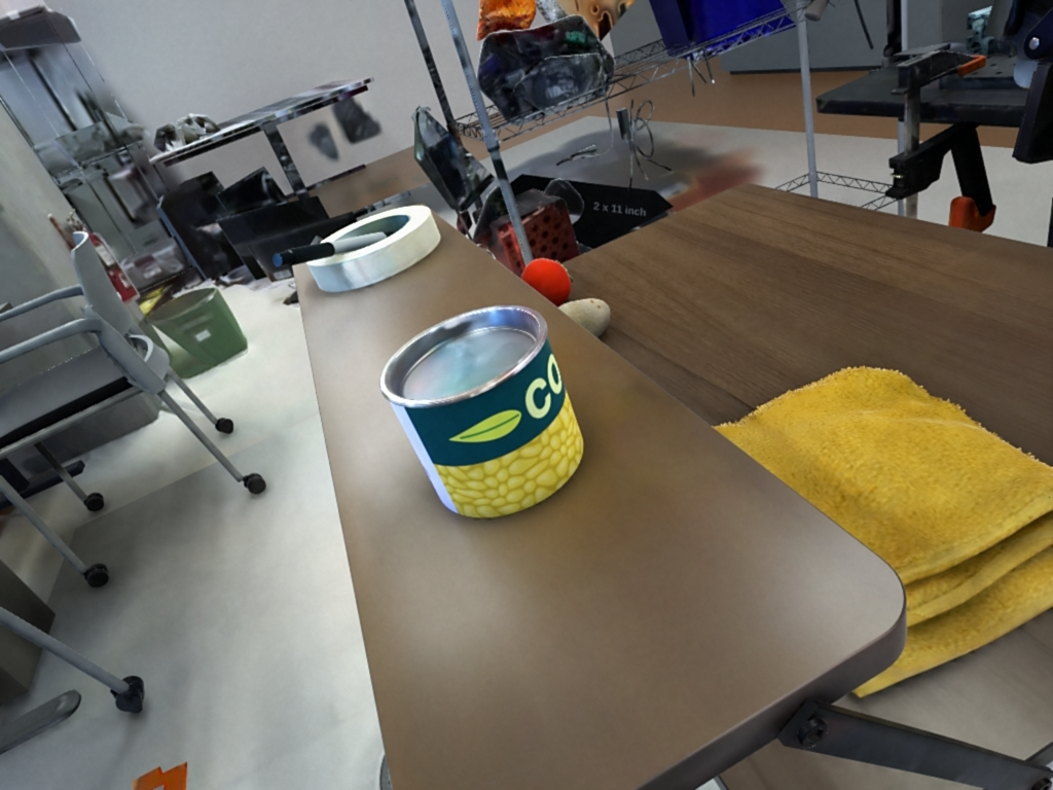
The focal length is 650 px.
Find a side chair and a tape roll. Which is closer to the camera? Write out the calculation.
Side chair: at (107, 313), depth ≈ 167.7 cm
Tape roll: at (409, 241), depth ≈ 52.0 cm
Compare the depths: 52.0 < 167.7
Answer: tape roll
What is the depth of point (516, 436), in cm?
23.1
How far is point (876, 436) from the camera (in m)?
0.363
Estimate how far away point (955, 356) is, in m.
0.439
